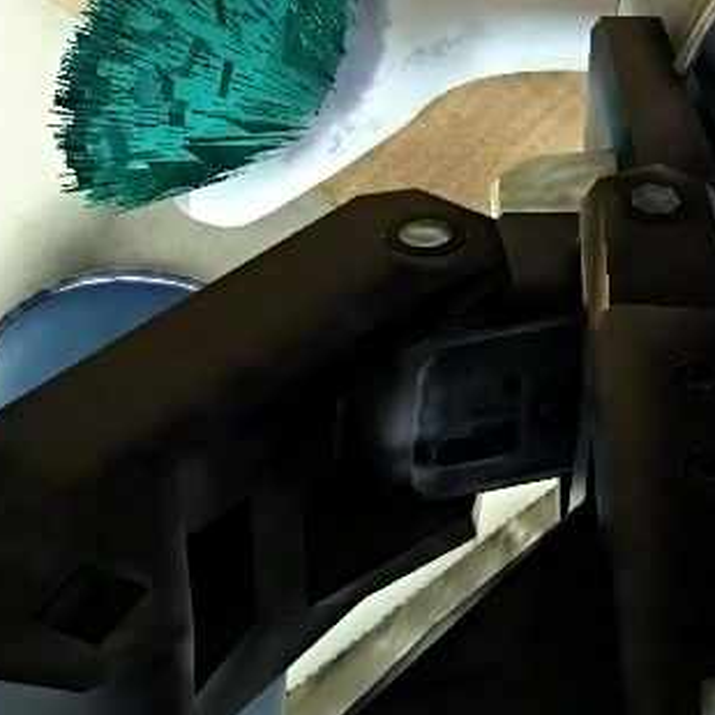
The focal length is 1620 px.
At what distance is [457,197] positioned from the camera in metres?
0.285

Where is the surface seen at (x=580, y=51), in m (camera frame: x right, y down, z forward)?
(0.033, -0.046, 0.239)

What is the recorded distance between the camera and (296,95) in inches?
8.90

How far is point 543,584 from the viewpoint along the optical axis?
0.313 feet

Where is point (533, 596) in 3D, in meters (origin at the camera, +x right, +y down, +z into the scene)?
(0.010, 0.014, 0.095)

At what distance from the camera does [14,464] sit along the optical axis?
0.318 ft

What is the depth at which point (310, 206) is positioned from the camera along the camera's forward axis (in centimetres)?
30.9

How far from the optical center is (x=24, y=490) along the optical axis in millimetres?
95

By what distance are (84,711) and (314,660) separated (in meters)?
0.311

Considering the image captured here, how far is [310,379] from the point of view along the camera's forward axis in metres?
0.109

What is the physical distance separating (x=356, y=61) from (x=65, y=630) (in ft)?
0.492

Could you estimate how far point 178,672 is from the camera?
0.088m

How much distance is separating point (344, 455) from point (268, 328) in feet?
0.077

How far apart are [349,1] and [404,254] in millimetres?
124

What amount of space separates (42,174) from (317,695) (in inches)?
5.79

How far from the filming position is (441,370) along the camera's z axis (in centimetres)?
12.2

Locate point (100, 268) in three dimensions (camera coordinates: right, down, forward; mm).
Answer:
(-50, -17, 319)
